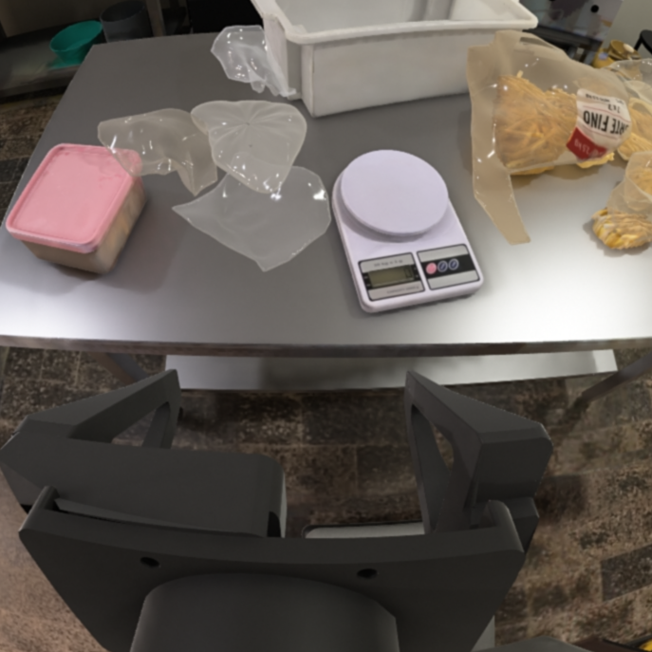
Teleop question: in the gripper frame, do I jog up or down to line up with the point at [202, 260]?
Down.
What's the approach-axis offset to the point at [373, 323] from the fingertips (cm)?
~32.2 cm.
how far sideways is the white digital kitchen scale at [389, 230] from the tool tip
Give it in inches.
3.7 in right.
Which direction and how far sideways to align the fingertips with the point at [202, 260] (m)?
0.135 m left.
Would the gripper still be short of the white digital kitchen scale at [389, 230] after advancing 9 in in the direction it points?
Yes.
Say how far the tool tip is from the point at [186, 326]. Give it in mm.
~367 mm.
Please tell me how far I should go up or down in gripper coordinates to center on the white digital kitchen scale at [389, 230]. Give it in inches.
1.7 in down.
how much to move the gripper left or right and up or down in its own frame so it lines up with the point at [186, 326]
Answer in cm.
14.3 cm left; 13.8 cm down.
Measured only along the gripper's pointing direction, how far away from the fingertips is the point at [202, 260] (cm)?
~37.8 cm.
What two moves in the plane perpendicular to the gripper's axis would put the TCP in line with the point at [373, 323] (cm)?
7.2 cm right; 13.9 cm down.
